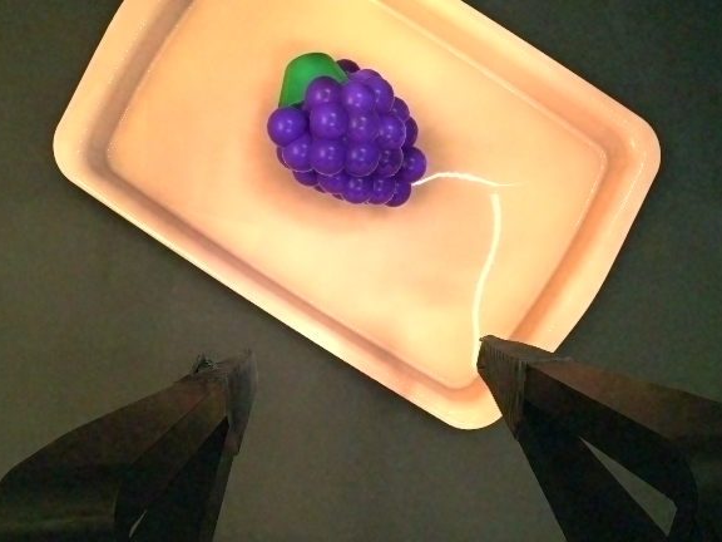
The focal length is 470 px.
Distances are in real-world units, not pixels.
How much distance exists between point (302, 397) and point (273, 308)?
0.042m

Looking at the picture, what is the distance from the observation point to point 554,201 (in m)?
0.209

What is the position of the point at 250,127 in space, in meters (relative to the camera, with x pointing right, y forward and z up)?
(-0.048, 0.201, 0.062)

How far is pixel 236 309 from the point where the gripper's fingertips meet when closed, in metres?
0.078

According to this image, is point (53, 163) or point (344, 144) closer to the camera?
point (344, 144)

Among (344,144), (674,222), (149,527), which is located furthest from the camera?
(674,222)

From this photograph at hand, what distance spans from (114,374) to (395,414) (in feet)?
0.400

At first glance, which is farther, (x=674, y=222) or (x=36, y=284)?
(x=674, y=222)

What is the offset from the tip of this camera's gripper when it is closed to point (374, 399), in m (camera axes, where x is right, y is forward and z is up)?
(0.005, 0.059, -0.032)

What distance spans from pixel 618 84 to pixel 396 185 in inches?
4.53

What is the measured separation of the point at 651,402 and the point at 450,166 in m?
0.136

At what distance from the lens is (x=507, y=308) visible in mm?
207

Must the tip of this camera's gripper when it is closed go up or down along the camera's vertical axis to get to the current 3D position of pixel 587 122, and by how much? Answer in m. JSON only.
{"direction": "up", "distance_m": 0.086}

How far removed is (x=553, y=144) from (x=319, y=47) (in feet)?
0.359

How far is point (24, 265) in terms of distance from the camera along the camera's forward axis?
0.195 m

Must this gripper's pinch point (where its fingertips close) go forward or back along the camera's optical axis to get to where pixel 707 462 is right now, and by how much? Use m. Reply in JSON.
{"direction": "back", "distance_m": 0.074}

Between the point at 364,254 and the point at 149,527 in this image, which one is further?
the point at 364,254

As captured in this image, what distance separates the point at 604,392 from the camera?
0.316 feet

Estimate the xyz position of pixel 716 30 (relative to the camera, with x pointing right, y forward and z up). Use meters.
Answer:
(0.155, 0.219, 0.105)

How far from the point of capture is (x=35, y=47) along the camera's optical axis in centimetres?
19.8

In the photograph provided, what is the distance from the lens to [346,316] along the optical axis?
0.662 feet

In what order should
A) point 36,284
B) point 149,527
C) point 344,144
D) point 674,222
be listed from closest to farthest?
1. point 149,527
2. point 344,144
3. point 36,284
4. point 674,222

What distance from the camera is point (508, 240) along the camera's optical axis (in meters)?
0.208

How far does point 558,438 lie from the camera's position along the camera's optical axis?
11.8 cm

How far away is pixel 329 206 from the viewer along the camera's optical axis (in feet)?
0.664

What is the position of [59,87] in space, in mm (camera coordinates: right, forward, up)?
(-132, 198, 80)

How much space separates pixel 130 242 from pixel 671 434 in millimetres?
195
